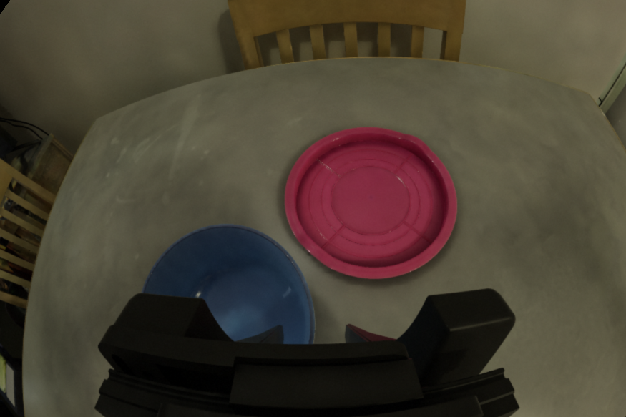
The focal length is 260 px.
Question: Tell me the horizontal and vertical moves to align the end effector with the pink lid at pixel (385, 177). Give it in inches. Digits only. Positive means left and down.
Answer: [-3.1, -1.7]

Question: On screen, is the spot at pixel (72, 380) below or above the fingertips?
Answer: below

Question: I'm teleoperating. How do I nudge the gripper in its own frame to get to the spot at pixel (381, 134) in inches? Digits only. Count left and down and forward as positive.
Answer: [-3.2, -3.4, 7.6]

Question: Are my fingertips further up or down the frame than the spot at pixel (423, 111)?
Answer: down

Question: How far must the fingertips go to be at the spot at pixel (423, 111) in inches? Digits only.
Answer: 12.2

